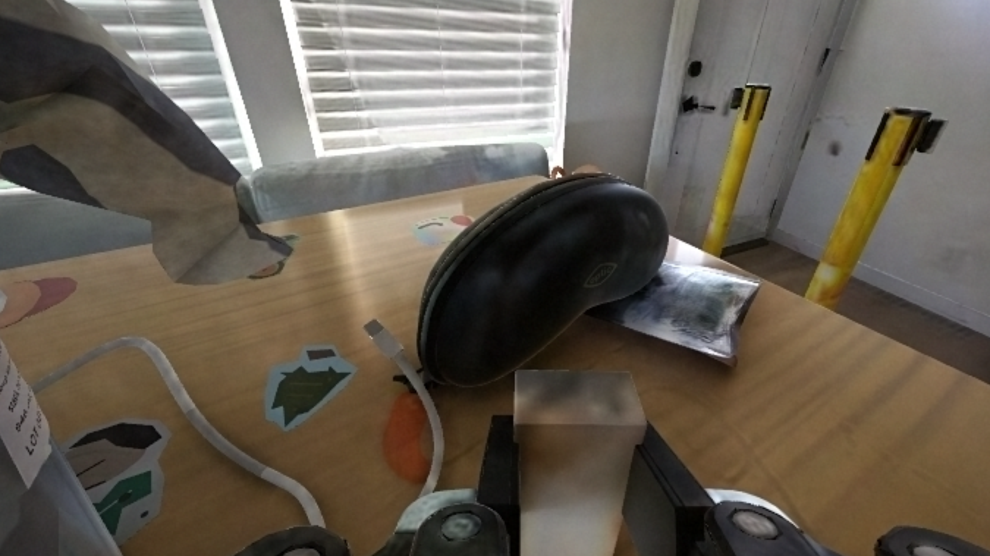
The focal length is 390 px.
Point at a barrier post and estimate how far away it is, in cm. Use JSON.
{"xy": [892, 145], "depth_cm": 74.9}
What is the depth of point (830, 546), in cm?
12.7
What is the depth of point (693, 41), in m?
1.579
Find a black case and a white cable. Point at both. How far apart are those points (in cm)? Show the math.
Black case: at (477, 322), depth ≈ 15.6 cm
White cable: at (97, 352), depth ≈ 15.8 cm
Gap across the image ≈ 15.5 cm
Depth gap = 15.8 - 15.6 = 0.2 cm
Distance = sqrt(gap across the image^2 + depth gap^2) = sqrt(15.5^2 + 0.2^2) = 15.5 cm
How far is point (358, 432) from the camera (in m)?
0.161
